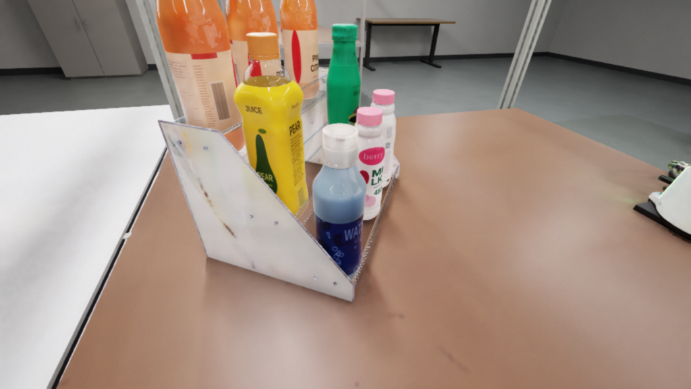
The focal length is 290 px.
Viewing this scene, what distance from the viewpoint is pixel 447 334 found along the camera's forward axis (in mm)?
353

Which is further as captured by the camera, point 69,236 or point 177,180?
point 177,180

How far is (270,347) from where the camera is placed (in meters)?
0.335

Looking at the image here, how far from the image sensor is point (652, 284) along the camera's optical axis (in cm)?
42.4

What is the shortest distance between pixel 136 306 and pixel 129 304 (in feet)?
0.038

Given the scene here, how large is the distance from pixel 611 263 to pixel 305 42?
0.613m

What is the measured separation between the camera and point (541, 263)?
45.2 cm

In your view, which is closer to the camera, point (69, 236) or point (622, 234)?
point (69, 236)

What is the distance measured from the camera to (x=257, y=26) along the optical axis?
1.143ft

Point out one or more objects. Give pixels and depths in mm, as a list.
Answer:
- green bottle (350, 85): 509 mm

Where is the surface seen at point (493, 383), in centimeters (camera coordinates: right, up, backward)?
(16.0, -20.4, -30.9)

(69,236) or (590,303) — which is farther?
(69,236)

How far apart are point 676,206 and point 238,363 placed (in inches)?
29.92

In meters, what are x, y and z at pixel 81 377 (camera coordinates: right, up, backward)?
(-0.279, -0.194, -0.304)

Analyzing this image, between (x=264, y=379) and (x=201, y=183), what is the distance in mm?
235

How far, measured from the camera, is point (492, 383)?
1.016ft

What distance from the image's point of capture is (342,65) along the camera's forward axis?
1.620 feet

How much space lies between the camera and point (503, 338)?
1.153 feet
